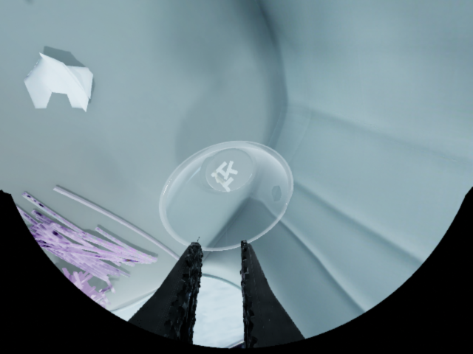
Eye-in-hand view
**Question:** Is the clear bowl near x=184, y=196 less than 14 centimetres away from the gripper tips or not?
**Answer:** Yes.

**Question:** Is the long thin rod near x=126, y=224 further left than the gripper is?
**Answer:** Yes.

**Question:** Fingertips: closer than 7 centimetres to the white paper scrap near x=54, y=72?
**Answer:** No.

**Question:** Along the tool's pointing axis, how far past the tip is the long thin rod near x=126, y=224? Answer in a sentence.
**Answer:** The along-axis distance from the fingertips to the long thin rod near x=126, y=224 works out to 7.9 centimetres.

**Question:** side-to-side offset of point x=24, y=81 from fingertips
Answer in a sentence.
**Answer:** The side-to-side move that centers the gripper on point x=24, y=81 is 11.9 centimetres to the left.

**Question:** Which is nearer the gripper: point x=47, y=58, or point x=92, y=256? Answer in a sentence.
**Answer:** Relative to the fingertips, the closer of point x=47, y=58 and point x=92, y=256 is point x=47, y=58.

**Question:** How far does the hand have to reach forward to get level with point x=24, y=81? Answer in a sentence.
**Answer:** The fingertips would draw even with point x=24, y=81 after a forward move of 7.1 centimetres.

